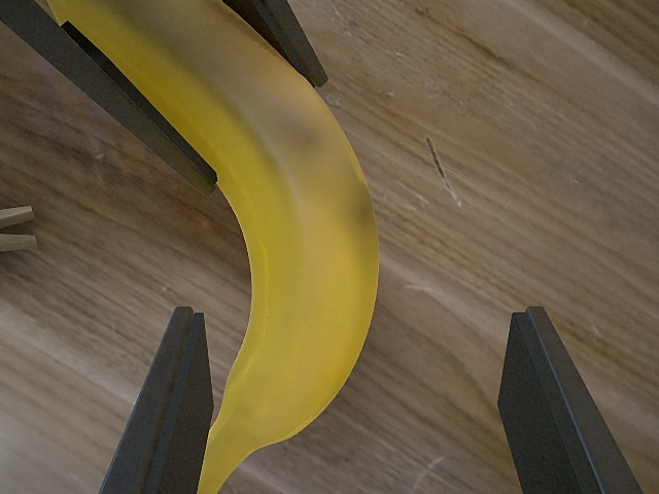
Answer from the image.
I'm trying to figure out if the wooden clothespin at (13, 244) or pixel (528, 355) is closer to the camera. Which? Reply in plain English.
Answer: The closer one is pixel (528, 355).
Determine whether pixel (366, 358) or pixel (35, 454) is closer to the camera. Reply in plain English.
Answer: pixel (35, 454)
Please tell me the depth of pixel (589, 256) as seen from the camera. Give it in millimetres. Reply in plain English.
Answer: Roughly 355 mm from the viewpoint.
